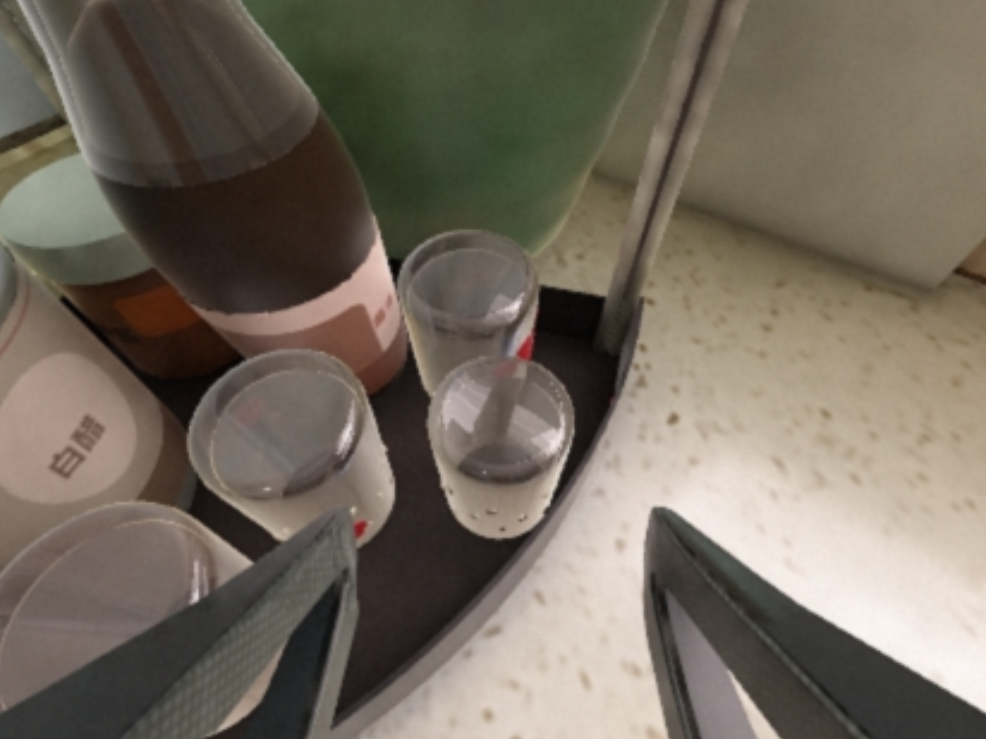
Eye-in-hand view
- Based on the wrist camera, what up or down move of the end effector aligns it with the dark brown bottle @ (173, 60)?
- 3.4 in up
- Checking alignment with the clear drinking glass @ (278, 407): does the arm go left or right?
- Left
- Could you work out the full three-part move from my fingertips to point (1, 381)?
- 4.7 in left, 0.8 in up, 1.2 in forward
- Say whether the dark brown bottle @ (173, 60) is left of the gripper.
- Yes
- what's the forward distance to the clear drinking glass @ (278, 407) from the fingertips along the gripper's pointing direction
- 2.0 in
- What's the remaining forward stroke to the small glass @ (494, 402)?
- 2.3 in
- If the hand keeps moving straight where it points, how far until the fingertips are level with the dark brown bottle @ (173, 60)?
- 1.1 in
